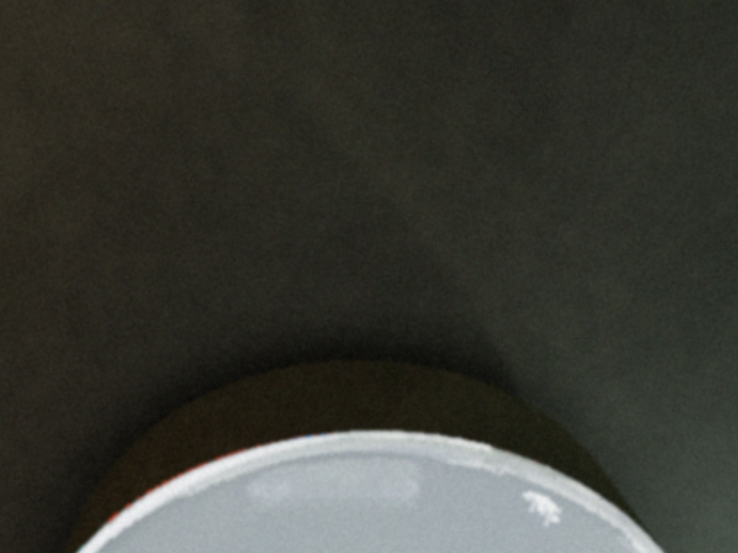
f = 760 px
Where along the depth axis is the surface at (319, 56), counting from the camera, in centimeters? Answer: 7.2 cm
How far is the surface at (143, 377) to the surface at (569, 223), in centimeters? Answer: 4.7 cm
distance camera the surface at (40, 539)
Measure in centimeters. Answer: 8.3 cm
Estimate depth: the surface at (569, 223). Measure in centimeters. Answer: 7.9 cm
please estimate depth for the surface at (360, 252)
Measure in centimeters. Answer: 7.8 cm
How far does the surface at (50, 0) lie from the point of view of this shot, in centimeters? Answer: 6.7 cm
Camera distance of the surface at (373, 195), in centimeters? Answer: 7.6 cm
